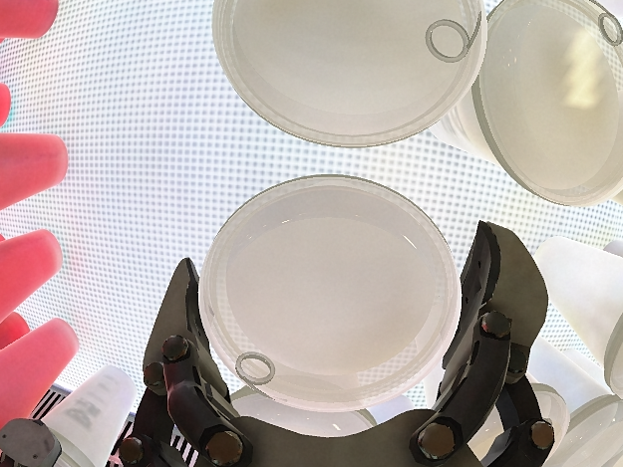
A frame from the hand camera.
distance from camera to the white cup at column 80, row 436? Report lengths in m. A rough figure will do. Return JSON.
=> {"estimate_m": 0.20}
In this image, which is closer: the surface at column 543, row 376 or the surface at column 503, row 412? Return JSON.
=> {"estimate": "surface at column 503, row 412"}
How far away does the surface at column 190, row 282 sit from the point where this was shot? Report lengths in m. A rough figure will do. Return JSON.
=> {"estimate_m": 0.11}
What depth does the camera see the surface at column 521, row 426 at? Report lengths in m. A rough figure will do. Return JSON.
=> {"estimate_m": 0.06}
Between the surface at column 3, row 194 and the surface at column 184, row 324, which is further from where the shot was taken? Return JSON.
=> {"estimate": "surface at column 3, row 194"}
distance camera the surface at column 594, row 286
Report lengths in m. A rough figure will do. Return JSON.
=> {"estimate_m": 0.16}
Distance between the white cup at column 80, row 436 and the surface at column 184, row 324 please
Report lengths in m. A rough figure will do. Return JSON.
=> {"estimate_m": 0.25}
